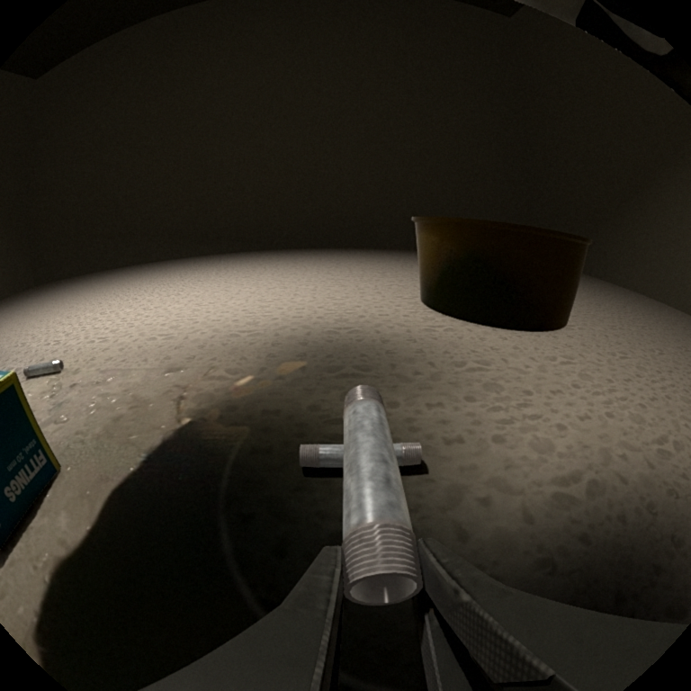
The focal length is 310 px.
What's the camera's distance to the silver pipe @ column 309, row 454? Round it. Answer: about 0.23 metres
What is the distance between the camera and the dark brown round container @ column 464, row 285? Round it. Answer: about 0.57 metres
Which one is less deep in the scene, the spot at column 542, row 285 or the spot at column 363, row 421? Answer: the spot at column 363, row 421
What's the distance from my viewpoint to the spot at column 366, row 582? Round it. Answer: about 0.06 metres
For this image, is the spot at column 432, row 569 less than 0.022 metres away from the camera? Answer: nope
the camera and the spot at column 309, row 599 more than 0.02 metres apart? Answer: yep
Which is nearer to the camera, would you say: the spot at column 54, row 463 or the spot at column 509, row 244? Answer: the spot at column 54, row 463
